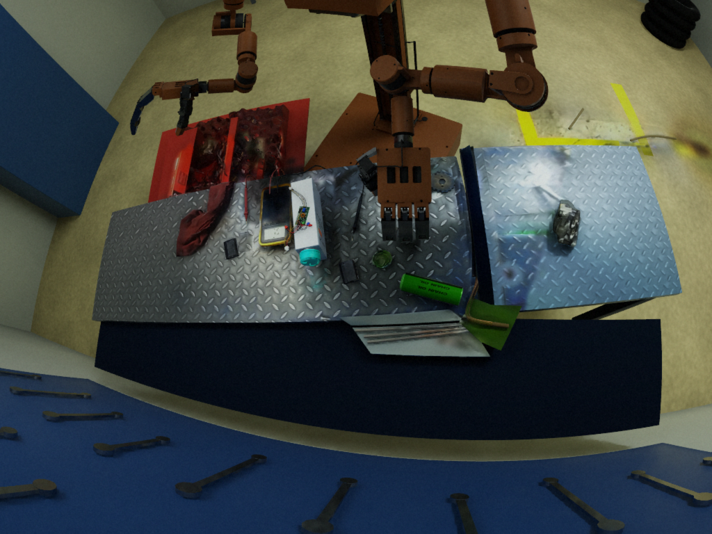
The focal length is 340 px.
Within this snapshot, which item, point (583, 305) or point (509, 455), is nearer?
point (583, 305)

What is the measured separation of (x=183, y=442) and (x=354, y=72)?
7.675 ft

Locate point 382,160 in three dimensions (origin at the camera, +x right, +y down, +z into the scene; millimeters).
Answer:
(58, -231, 717)

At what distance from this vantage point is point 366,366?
0.842 m

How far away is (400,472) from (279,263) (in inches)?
24.68

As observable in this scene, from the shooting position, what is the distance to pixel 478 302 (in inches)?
30.98

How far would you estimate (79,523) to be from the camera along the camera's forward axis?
0.194 metres

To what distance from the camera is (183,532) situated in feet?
0.851

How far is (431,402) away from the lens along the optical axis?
0.786 m

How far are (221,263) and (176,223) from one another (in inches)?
10.45

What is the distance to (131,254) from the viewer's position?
1.063 meters

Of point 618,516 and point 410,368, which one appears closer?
point 618,516

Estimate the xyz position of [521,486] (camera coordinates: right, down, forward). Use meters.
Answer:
(0.311, 0.412, 0.494)

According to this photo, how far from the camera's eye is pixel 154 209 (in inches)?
43.44

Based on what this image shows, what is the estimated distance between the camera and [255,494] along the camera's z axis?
1.383 feet

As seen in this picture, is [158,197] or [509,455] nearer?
[509,455]

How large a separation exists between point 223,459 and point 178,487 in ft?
0.697
